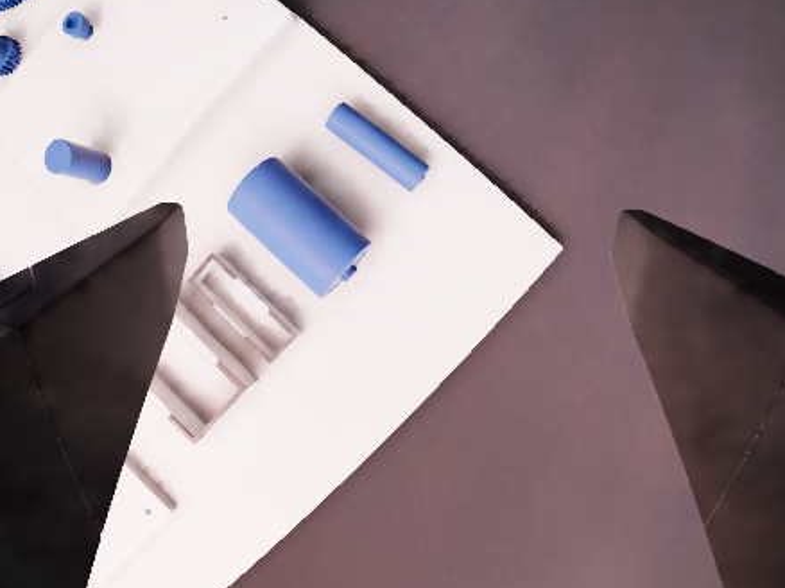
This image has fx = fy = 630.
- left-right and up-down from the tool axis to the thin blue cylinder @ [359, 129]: Left: 1 centimetre, down: 4 centimetres.
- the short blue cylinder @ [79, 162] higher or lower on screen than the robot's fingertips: Higher.
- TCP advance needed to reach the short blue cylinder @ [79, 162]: 15 centimetres.
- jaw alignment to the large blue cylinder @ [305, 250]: Left: 3 centimetres, down: 8 centimetres.
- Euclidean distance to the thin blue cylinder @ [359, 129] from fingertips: 17 centimetres.
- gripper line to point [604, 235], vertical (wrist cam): Down: 9 centimetres.
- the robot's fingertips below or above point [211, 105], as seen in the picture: Below.
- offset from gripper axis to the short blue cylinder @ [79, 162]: Left: 14 centimetres, down: 5 centimetres.
